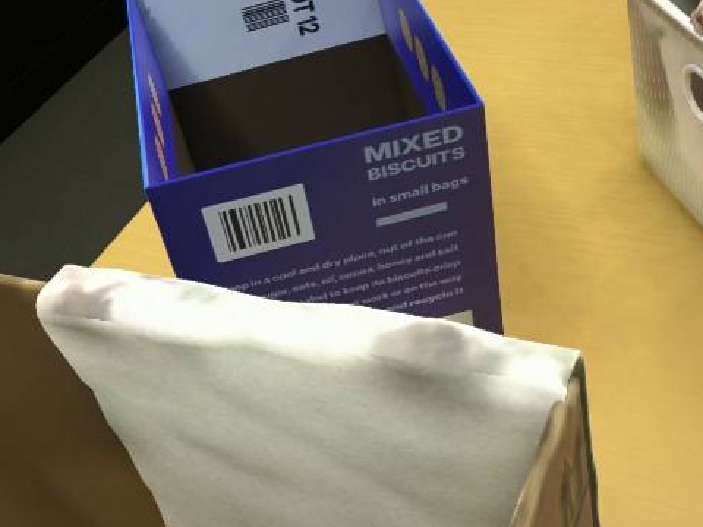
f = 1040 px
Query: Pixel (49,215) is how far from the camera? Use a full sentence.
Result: The estimated depth of pixel (49,215) from the camera is 222.7 centimeters.
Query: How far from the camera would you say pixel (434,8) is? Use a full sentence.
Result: The estimated depth of pixel (434,8) from the camera is 102.1 centimeters.
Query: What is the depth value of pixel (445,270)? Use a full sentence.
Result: From the lens, pixel (445,270) is about 54.0 centimeters away.
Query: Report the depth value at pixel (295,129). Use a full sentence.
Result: The distance from the camera to pixel (295,129) comes out to 74.6 centimeters.
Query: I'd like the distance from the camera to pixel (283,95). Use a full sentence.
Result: The distance from the camera to pixel (283,95) is 72.8 centimeters.
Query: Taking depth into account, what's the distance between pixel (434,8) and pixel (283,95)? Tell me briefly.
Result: Straight-line distance, pixel (434,8) to pixel (283,95): 34.6 centimeters.
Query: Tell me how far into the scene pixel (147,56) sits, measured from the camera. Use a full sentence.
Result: The range from the camera to pixel (147,56) is 64.2 centimeters.
